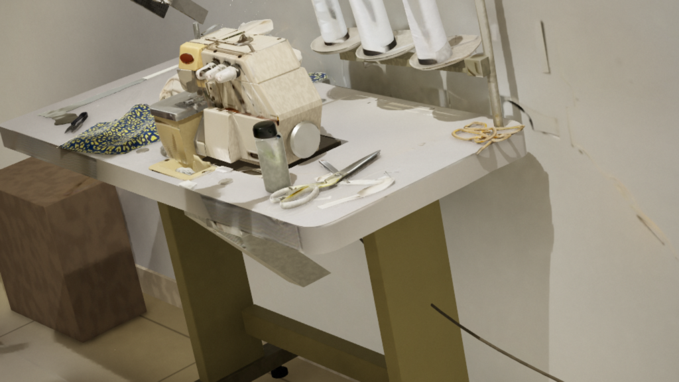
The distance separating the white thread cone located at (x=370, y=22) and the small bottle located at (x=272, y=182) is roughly 0.4 metres.
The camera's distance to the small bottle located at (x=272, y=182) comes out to 2.5 metres.
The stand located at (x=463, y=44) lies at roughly 2.7 metres from the camera.
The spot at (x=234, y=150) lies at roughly 2.7 metres from the camera.
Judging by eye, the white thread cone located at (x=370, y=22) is 2.7 metres from the camera.
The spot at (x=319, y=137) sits 2.6 metres from the camera.
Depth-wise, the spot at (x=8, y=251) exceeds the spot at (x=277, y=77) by 1.4 metres.
